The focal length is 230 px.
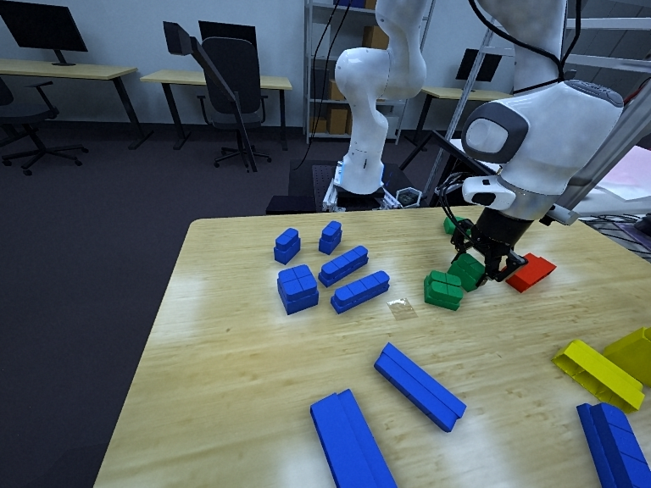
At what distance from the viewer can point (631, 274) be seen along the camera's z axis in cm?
60.5

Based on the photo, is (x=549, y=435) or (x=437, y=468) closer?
(x=437, y=468)

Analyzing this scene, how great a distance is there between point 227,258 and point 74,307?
1.352 m

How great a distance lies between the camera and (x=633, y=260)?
64.9cm

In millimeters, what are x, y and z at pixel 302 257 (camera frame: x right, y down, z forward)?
(-55, 33, 559)

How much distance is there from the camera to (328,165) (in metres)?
1.146

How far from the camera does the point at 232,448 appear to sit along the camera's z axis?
296 millimetres

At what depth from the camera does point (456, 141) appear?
1611mm

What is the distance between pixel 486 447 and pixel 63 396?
1.477m

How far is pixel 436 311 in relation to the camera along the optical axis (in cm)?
47.4

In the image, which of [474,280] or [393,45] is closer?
[474,280]

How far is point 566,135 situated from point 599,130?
0.031m

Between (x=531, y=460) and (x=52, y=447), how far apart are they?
1431 millimetres

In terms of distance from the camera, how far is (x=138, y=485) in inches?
10.51

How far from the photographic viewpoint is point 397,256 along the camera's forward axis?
58.9 centimetres

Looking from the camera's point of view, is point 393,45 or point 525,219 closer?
point 525,219

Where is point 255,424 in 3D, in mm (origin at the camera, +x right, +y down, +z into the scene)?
(-94, 243, 316)
